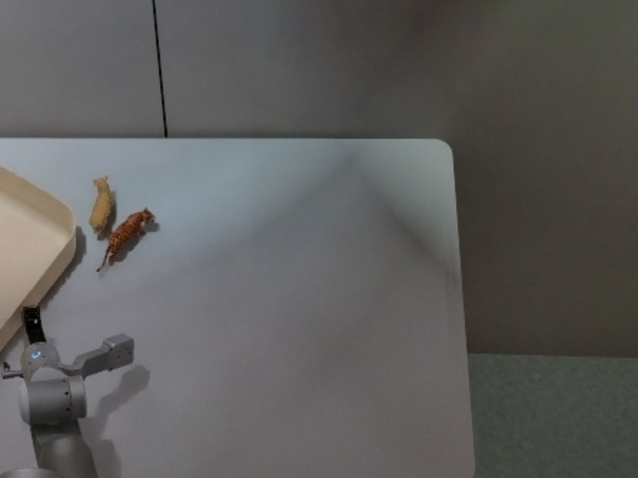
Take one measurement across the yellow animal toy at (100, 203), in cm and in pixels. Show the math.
True size ≈ 10.3 cm
Edge pixels: (97, 240), (104, 176)
Size in pixels = √((104 − 97)² + (240 − 176)²) = 64 px
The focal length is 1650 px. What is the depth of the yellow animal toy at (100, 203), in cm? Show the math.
Distance from the camera = focal length × true size / size in pixels = 1650 × 10.3 / 64 = 265.5 cm
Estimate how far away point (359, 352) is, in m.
2.50
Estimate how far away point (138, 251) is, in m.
2.61
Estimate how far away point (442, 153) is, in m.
2.69
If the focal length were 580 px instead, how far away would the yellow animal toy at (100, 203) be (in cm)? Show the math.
Distance from the camera = focal length × true size / size in pixels = 580 × 10.3 / 64 = 93.3 cm
